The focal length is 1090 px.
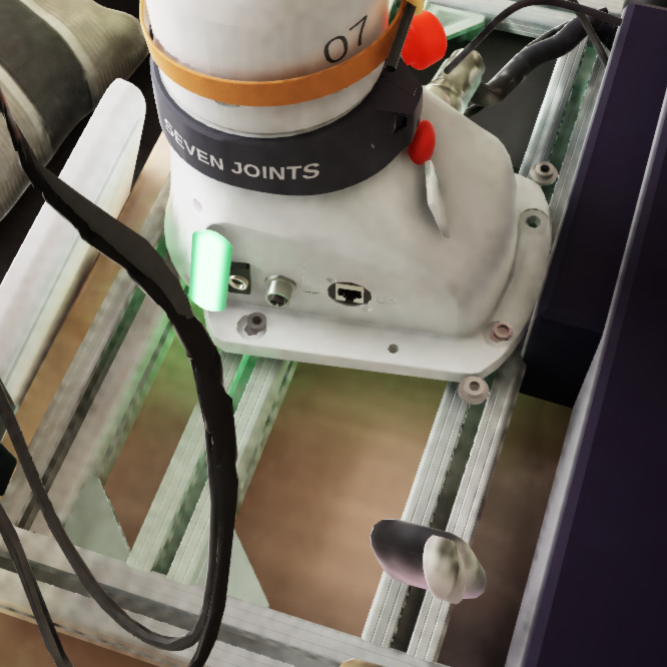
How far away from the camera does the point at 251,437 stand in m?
0.588

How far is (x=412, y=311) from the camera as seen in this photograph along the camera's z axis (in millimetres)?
583

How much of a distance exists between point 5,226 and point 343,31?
686 millimetres

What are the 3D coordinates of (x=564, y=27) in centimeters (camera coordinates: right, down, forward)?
(14.5, -19.3, 69.9)

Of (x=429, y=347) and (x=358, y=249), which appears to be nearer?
(x=358, y=249)

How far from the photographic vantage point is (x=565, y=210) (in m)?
0.602

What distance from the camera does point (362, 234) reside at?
1.777 ft

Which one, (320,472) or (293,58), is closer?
(293,58)

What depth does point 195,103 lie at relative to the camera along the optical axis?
1.628ft

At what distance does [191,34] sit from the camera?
45.6 cm

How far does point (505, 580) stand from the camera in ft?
1.925

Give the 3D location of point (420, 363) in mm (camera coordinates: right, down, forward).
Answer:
(46, 16, 590)

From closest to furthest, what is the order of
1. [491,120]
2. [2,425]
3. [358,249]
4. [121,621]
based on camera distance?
1. [121,621]
2. [2,425]
3. [358,249]
4. [491,120]

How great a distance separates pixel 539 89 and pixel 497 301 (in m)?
0.202

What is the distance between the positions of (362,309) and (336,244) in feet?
0.187

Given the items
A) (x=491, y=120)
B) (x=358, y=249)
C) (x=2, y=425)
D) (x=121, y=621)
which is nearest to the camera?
(x=121, y=621)

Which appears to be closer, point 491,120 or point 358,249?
point 358,249

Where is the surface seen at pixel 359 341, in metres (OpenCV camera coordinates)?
(0.014, 0.004, 0.597)

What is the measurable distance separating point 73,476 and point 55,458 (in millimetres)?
23

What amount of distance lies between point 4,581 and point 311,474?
0.177 m

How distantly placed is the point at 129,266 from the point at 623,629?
0.882ft

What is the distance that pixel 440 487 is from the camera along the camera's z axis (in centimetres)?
57.2

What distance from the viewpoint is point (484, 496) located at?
57.0 cm
